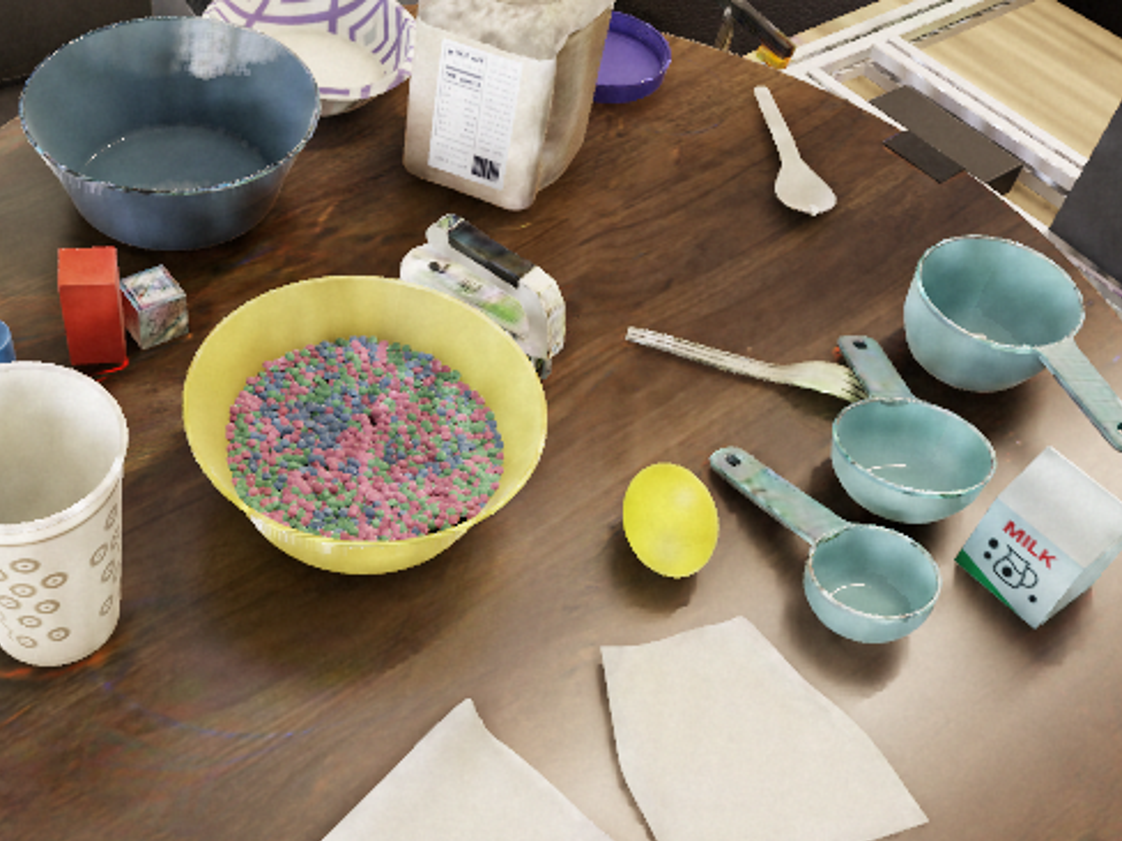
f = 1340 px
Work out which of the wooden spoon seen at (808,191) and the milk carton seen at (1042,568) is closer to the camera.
the milk carton
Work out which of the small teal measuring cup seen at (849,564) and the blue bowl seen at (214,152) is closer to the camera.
the small teal measuring cup
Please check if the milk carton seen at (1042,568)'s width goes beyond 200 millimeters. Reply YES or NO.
NO
